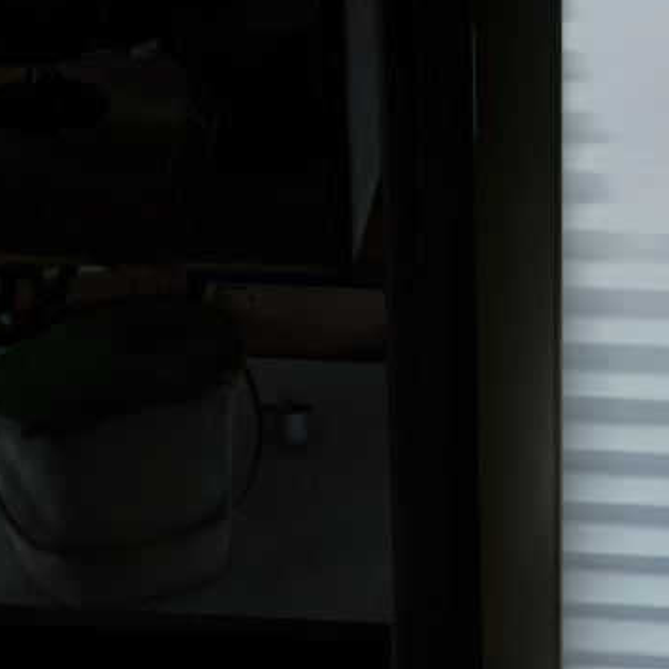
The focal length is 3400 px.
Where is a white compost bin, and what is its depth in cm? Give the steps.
Pixel: (104, 409)
Endpoints: (88, 316), (162, 593)
Apparent size = √((162 - 88)² + (593 - 316)²) = 287 px
Actual size ≈ 28.4 cm
Depth = focal length × actual size / apparent size = 3400 × 28.4 / 287 = 336.4 cm
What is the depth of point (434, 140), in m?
2.695
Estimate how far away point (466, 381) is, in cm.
280.8
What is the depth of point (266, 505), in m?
3.478
